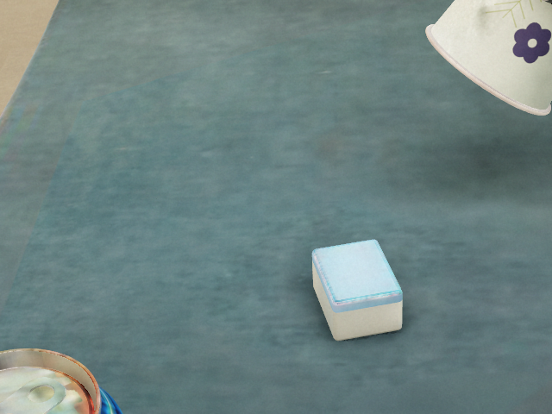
Range to the spot at (163, 164)?
66.8 cm

Estimate the camera's range to the small block at (341, 287).
53.3 cm

Between the spot at (278, 75) and the spot at (518, 333), which is further from where the shot was taken?
The spot at (278, 75)

Looking at this photo, what's the depth of the spot at (228, 282)?
57.7 cm

If you measured from the camera, would the spot at (343, 393) or the spot at (125, 32) be closer?
The spot at (343, 393)

Could you estimate how far the spot at (352, 412) is from the camera?
50.0 cm

